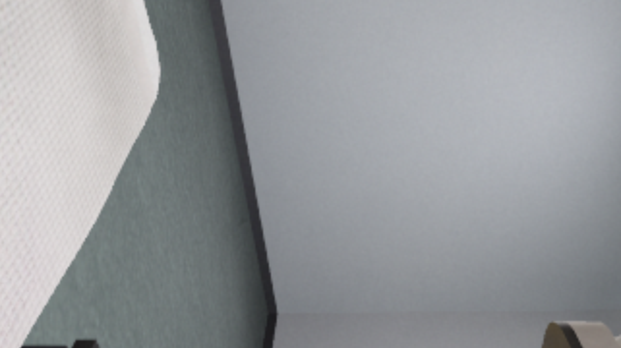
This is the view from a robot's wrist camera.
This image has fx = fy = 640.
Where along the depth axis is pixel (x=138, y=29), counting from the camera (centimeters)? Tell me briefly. Looks like 83.0 cm.
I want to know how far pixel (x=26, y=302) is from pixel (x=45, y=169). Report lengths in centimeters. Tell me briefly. Looks like 12.1 cm.
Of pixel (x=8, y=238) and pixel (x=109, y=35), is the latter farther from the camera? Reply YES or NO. YES
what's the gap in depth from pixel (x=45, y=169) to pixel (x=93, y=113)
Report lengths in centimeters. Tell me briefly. I'd say 10.1 cm.
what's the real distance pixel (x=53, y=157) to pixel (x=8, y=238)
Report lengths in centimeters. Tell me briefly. Roughly 10.1 cm.
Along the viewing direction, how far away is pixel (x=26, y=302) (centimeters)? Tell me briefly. It's about 56.4 cm away.
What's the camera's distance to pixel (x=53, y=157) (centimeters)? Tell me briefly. Approximately 61.1 cm.
